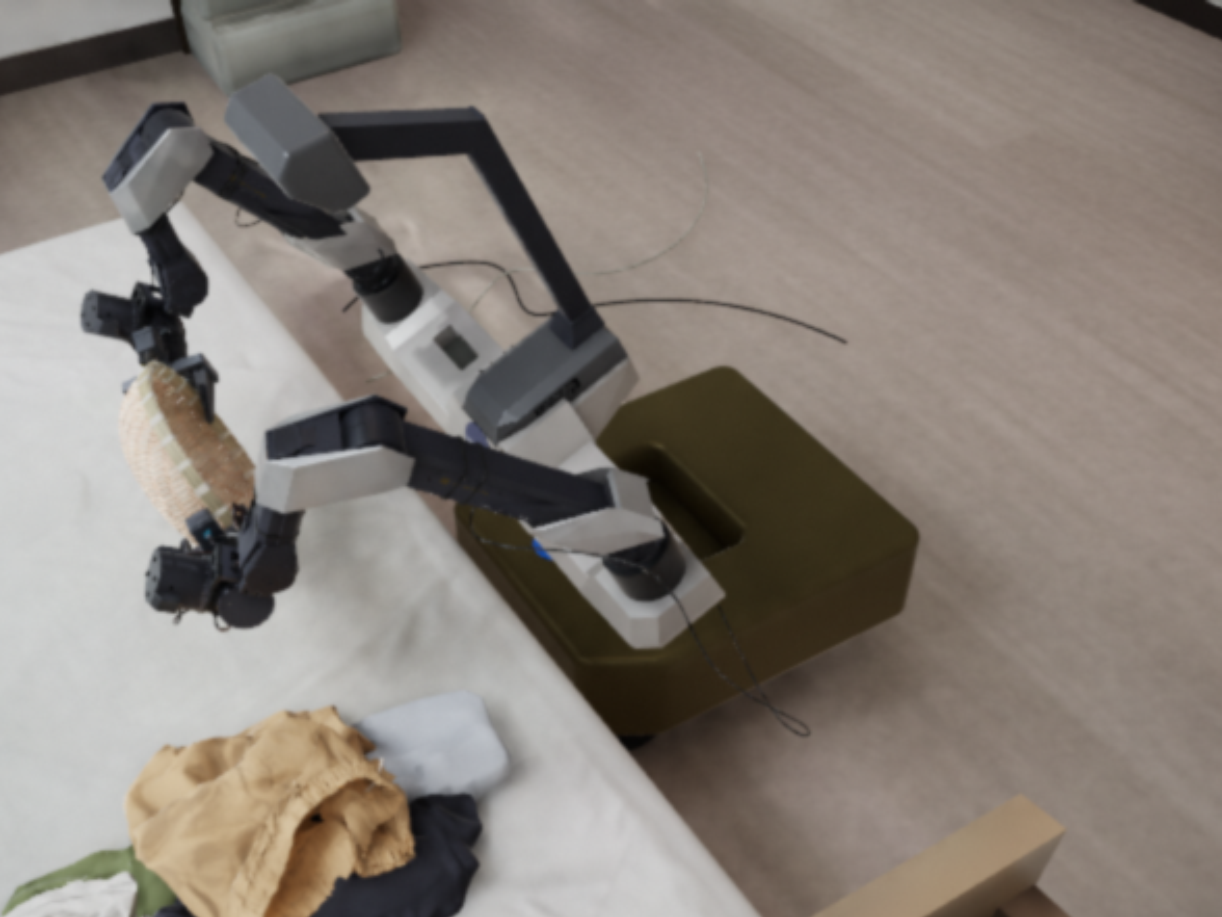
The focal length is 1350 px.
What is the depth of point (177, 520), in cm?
156.1
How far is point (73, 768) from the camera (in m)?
1.58
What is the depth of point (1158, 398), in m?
2.66
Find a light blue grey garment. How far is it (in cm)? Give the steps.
Pixel: (460, 743)
Edge pixels: (386, 771), (498, 733)
Span in the image = √((498 − 386)² + (771 − 733)²) = 118 px
True span ≈ 13.4 cm
Depth = focal length × true span / span in the image = 1350 × 13.4 / 118 = 153.3 cm
